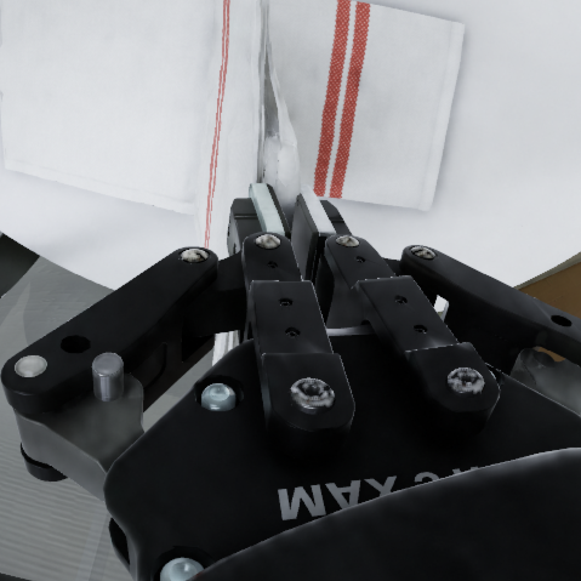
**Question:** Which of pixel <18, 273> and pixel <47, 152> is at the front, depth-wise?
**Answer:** pixel <47, 152>

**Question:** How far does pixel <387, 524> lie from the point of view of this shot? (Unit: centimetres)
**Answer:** 4.4

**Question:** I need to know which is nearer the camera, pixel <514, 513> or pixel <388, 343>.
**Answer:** pixel <514, 513>

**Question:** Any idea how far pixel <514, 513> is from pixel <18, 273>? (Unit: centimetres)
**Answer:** 43.9

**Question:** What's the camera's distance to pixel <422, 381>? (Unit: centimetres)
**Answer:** 8.3

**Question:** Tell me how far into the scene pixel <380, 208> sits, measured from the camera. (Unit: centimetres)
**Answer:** 40.7

